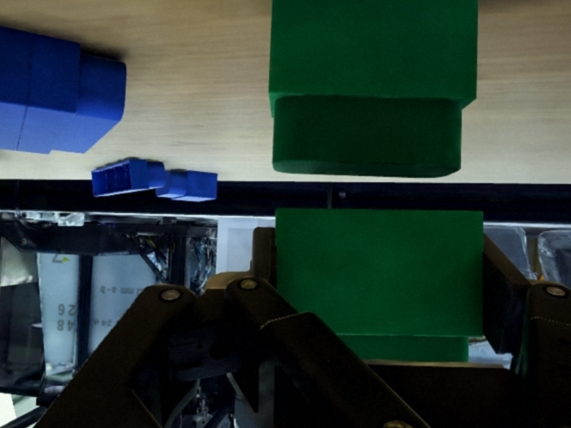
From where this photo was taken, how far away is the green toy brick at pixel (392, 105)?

It's roughly 153 mm from the lens.

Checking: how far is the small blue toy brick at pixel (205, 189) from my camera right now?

Estimated at 597 mm.

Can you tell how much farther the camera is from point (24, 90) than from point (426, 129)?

Point (24, 90) sits 49 mm further back.

